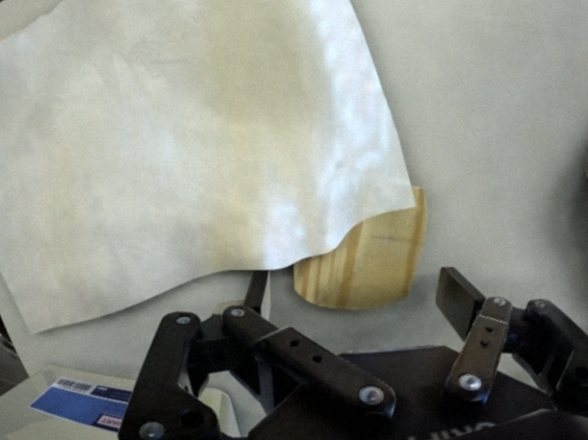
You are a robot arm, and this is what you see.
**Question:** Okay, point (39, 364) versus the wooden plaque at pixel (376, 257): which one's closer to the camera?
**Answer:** the wooden plaque at pixel (376, 257)

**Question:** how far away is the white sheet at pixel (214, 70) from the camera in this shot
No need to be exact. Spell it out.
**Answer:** fourteen centimetres

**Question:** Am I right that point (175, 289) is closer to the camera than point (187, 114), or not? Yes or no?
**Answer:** no

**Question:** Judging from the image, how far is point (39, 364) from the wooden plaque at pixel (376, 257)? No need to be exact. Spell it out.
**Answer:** twenty-seven centimetres

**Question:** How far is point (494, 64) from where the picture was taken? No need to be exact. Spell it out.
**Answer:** fourteen centimetres

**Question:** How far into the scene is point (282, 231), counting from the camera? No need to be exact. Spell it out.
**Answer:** fourteen centimetres

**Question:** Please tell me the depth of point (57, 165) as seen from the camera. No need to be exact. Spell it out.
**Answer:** fifteen centimetres

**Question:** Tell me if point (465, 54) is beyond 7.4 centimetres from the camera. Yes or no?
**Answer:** yes

